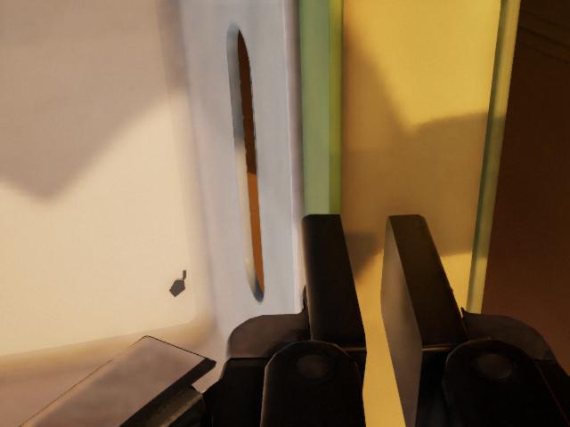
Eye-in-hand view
Input: Judging from the image, how far is pixel [99, 8] from pixel [192, 189] in centimetres?
Output: 9.5
Input: 20 centimeters — is pixel [99, 8] closer than that to the camera? Write 1 for yes and 0 for no.
Output: 0
Input: From where this photo was taken, how far away is pixel [161, 316] in centimetres?
Output: 36.0
Input: What's the additional depth of pixel [118, 4] compared with pixel [272, 383] in centimetres?
Output: 21.2
Input: Tell me the distance from the viewpoint to pixel [173, 336]. I need it in centimetres.
Output: 36.5
